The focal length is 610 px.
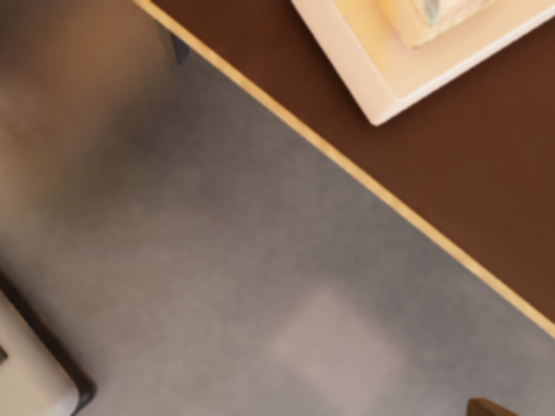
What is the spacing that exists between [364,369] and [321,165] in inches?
16.64

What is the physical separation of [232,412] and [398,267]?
1.453 ft

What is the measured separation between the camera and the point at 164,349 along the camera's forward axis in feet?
3.918

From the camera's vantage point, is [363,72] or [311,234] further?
[311,234]

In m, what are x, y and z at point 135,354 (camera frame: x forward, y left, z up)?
(1.189, 0.278, -0.287)

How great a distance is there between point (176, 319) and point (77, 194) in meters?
0.319

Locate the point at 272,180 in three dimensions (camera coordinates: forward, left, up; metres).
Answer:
(1.248, 0.011, 0.057)

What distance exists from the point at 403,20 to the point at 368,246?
3.387 ft

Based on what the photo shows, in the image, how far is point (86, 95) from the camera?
123.5 centimetres

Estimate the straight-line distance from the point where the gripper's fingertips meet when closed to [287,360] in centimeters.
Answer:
113.5

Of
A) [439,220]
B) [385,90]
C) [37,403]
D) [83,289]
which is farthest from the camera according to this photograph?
[83,289]

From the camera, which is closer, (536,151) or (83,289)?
(536,151)

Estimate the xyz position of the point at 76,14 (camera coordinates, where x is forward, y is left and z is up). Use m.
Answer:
(1.251, 0.417, 0.399)

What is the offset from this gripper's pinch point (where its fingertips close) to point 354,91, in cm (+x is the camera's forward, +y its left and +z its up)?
(17.2, -4.6, 9.4)

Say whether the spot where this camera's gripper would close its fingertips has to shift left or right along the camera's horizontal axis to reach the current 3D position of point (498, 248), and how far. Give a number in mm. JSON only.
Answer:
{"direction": "right", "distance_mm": 113}

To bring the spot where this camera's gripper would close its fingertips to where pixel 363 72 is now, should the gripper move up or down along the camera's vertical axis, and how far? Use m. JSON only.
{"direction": "up", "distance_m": 0.098}

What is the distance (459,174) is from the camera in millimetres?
285

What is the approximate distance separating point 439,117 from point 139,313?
1.007 metres

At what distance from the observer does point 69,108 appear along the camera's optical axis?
1.230 metres

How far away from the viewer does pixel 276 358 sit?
1210 mm

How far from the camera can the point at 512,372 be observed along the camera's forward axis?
49.02 inches

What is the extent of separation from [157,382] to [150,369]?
0.030 metres

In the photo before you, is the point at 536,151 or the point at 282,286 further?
the point at 282,286

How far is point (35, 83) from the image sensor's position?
1230 mm

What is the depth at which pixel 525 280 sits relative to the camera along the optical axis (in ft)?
0.926

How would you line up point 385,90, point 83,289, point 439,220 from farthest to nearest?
point 83,289 > point 439,220 > point 385,90

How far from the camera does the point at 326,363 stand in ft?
3.992
